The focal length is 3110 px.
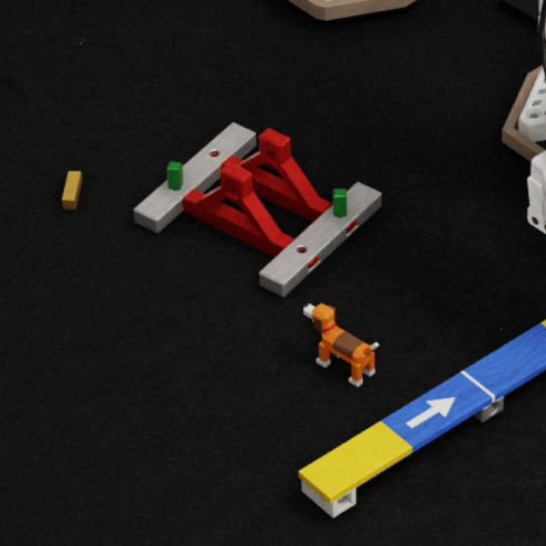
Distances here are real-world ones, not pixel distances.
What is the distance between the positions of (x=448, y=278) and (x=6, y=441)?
274 millimetres

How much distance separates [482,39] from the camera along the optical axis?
75.84 inches

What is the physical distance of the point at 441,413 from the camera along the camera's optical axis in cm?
166.5

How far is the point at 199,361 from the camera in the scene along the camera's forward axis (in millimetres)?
1726

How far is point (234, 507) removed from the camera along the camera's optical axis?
5.397 ft

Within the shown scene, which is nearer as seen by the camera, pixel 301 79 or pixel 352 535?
pixel 352 535

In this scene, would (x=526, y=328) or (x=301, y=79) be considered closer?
(x=526, y=328)

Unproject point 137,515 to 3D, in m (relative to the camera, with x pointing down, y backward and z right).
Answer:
(0.128, -1.643, -0.072)

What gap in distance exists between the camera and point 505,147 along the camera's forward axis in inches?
72.89

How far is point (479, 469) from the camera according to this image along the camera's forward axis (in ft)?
5.448

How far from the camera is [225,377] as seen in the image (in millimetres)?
1716

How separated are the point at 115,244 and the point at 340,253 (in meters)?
0.131

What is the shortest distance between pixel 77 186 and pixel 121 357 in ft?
0.457

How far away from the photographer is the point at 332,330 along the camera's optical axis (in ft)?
5.594

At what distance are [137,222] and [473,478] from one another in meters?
0.277

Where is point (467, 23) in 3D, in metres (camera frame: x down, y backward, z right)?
(-0.155, -1.938, 0.121)
